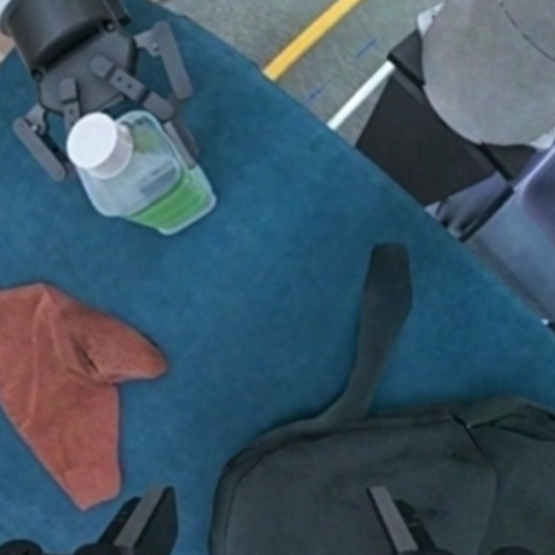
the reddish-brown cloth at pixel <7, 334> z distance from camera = 35.7 cm
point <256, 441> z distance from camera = 33.9 cm
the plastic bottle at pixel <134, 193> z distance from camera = 22.2 cm
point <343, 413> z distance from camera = 32.7 cm
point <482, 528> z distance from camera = 28.9 cm
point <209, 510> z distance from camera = 35.9 cm
